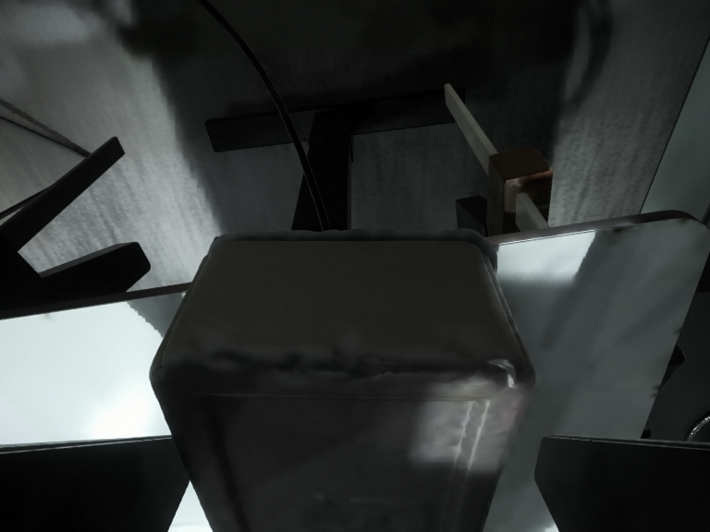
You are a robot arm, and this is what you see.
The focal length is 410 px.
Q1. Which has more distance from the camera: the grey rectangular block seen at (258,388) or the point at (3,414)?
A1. The point at (3,414).

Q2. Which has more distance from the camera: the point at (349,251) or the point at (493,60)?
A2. The point at (493,60).

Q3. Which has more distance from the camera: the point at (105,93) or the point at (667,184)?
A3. The point at (667,184).

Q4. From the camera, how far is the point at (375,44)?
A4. 90.0 cm.

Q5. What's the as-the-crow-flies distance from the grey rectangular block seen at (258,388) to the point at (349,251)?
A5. 2.6 cm.

